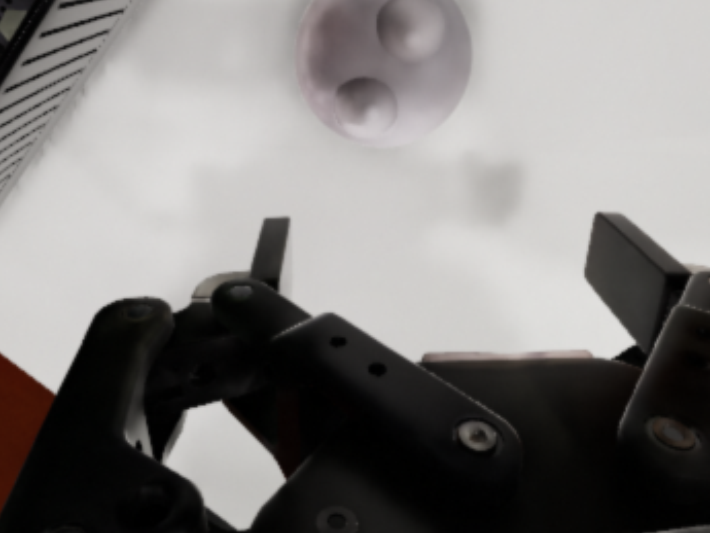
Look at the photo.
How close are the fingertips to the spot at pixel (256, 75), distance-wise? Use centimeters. Looks like 12.7 centimeters.
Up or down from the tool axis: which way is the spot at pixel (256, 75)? Move the gripper up.
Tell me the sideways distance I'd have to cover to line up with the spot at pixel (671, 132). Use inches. About 5.4 inches right, I think.
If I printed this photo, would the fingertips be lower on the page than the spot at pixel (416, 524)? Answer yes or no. No.
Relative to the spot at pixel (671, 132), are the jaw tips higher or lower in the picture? The jaw tips are lower in the picture.
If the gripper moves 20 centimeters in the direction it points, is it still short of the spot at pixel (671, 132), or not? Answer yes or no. No
